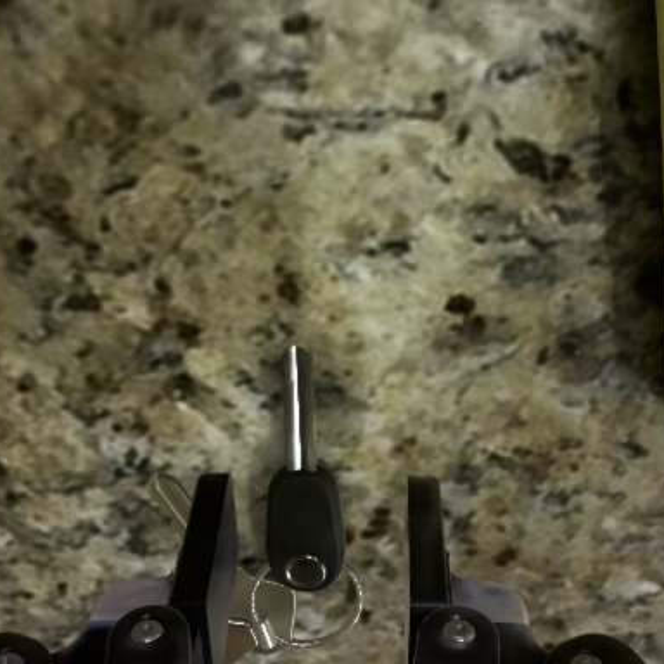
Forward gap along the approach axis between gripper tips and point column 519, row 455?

About 0.018m.

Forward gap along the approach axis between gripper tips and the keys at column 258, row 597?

About 0.013m.

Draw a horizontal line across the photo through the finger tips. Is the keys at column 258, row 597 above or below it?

Below.

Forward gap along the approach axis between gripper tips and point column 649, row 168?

About 0.020m.

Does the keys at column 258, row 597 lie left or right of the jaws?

Left.

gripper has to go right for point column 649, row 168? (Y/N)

Y.

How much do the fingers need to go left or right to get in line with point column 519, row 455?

Right by 0.043m.

